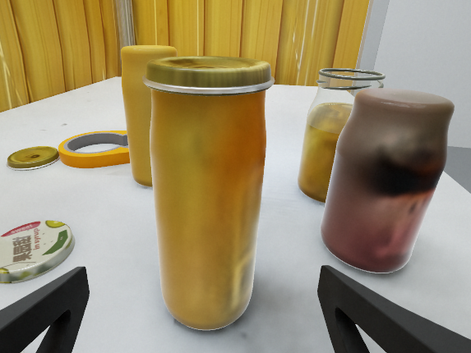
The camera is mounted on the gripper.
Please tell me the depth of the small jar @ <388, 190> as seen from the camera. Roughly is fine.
0.17 meters or so.
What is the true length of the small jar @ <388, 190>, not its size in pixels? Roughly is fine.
Looks like 0.12 meters.
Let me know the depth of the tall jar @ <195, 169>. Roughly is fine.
It's 0.12 meters away.
